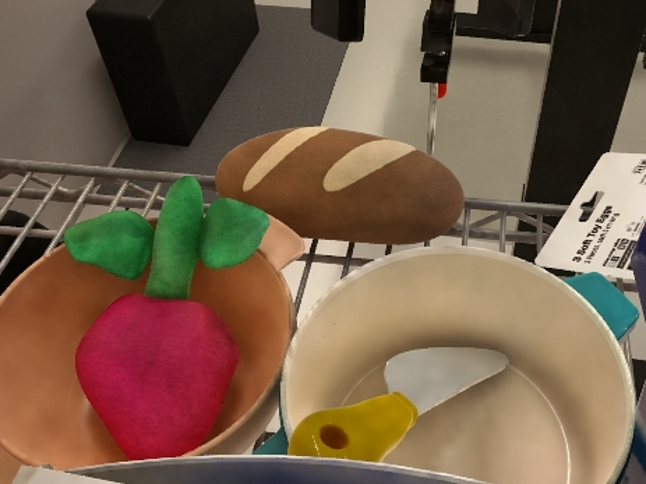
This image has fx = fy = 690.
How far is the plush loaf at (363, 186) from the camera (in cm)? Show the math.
True size ≈ 13.0 cm
Edges: (216, 174), (464, 195)
Size in pixels = √((464 − 216)² + (195 − 174)²) = 249 px
Distance from the camera = focal length × true size ÷ size in pixels = 690 × 13.0 ÷ 249 = 36.0 cm
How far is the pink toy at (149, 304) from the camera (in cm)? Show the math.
True size ≈ 11.1 cm
Edges: (118, 445), (177, 180)
Size in pixels = √((177 − 118)² + (445 − 180)²) = 271 px
Distance from the camera = focal length × true size ÷ size in pixels = 690 × 11.1 ÷ 271 = 28.3 cm
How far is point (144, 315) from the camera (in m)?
0.273
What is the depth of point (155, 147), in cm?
154.6
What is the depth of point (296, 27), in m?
1.877
